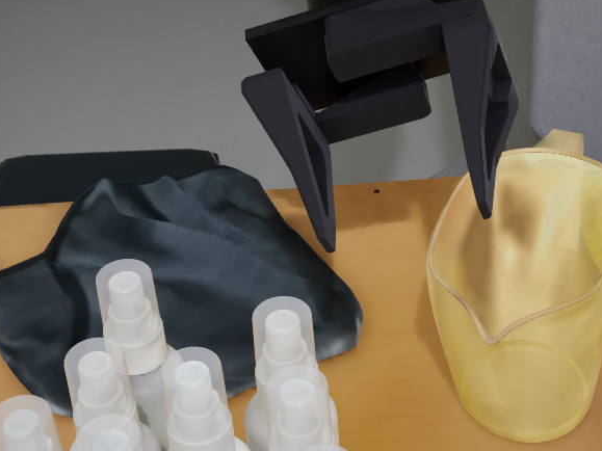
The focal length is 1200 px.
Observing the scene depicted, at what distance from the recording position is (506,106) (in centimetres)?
53.2

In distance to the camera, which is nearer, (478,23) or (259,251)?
(478,23)

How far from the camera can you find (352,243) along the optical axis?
0.725m

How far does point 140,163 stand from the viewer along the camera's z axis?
1357 millimetres

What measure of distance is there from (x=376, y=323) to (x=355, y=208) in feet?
0.362

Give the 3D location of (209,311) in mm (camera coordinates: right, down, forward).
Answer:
(-51, 48, 669)

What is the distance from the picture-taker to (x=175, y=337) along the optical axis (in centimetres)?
65.1

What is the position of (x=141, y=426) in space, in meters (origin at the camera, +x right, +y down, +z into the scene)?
(-0.062, 0.078, 0.469)

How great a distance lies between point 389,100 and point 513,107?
5.6 cm

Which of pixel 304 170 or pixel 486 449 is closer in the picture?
pixel 304 170

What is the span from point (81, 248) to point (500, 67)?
307 millimetres

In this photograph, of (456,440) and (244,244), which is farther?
(244,244)

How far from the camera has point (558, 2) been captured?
840 millimetres

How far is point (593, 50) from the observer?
86.3 centimetres

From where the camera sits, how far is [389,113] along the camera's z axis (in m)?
0.556

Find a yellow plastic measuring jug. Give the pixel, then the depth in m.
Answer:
(520, 303), 0.636 m

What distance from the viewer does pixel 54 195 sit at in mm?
1319

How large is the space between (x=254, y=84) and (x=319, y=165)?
54 mm
